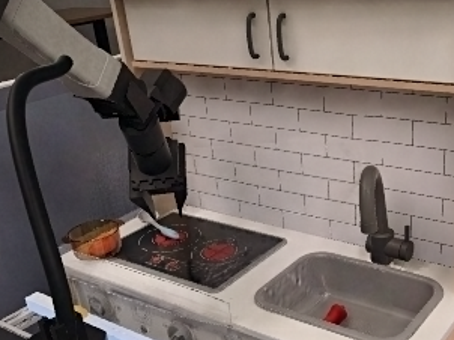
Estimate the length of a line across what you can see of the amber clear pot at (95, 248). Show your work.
Physical span ≈ 9.5 cm
Edges: (60, 239), (120, 239)
Span in pixels = 120 - 60 = 60 px
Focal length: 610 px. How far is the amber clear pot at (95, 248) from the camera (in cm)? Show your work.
Distance = focal length * physical span / span in pixels = 610 * 9.5 / 60 = 96.6 cm
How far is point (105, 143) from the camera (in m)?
1.274
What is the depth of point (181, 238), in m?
1.069
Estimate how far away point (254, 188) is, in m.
1.092
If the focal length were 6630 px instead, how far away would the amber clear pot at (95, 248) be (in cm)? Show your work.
Distance = focal length * physical span / span in pixels = 6630 * 9.5 / 60 = 1049.8 cm
